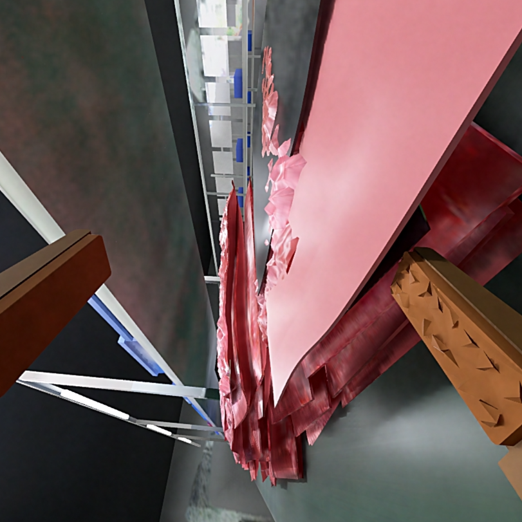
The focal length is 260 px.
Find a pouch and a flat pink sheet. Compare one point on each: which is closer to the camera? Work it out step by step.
Pouch: pixel (239, 335), depth ≈ 26.5 cm
Flat pink sheet: pixel (448, 15), depth ≈ 4.1 cm
Compare the depths: 4.1 < 26.5
Closer to the camera: flat pink sheet
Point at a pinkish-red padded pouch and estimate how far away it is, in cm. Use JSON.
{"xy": [282, 251], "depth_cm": 14.2}
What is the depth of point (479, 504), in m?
0.084
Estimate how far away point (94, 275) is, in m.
0.063
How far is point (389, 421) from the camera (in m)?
0.141
